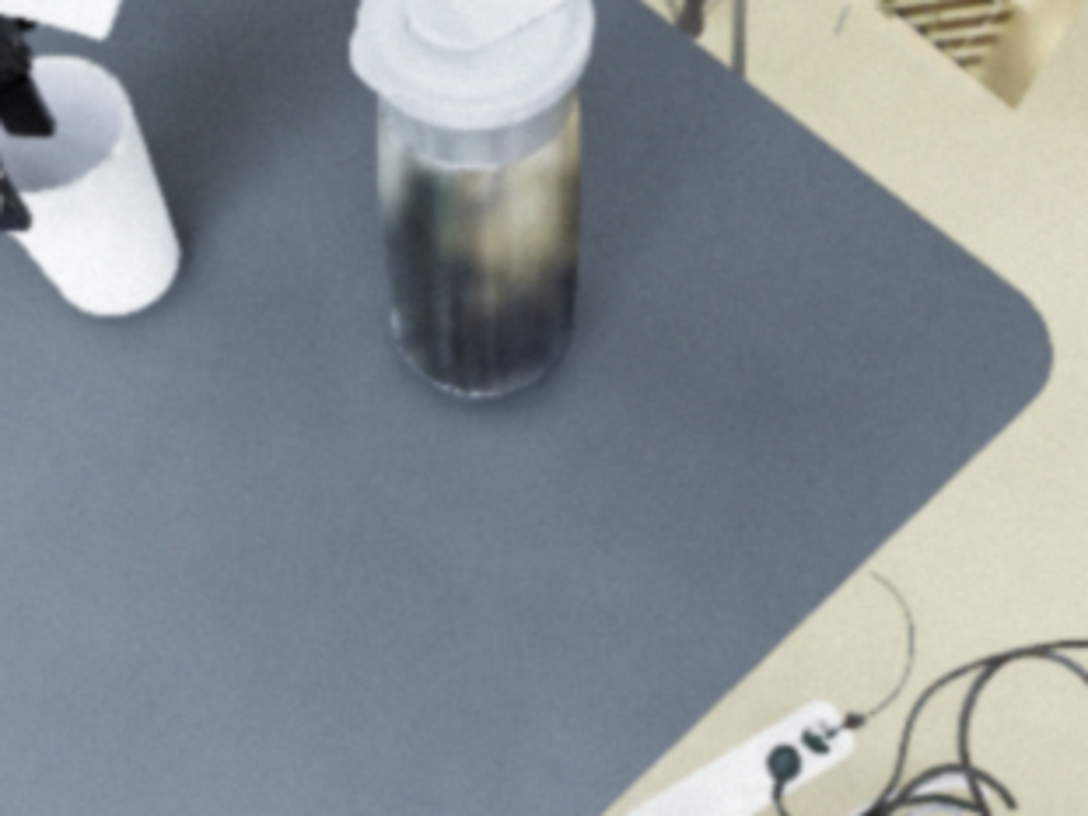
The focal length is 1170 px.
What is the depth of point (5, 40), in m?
0.46
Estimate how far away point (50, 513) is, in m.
0.60
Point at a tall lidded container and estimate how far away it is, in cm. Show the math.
Position in the image: (502, 292)
Edges: (384, 241), (577, 241)
Span in the image = 577 - 384 = 193 px
Physical span ≈ 8.6 cm
Distance = focal length · physical span / span in the image = 1170 · 8.6 / 193 = 52.1 cm
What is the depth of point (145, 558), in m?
0.59
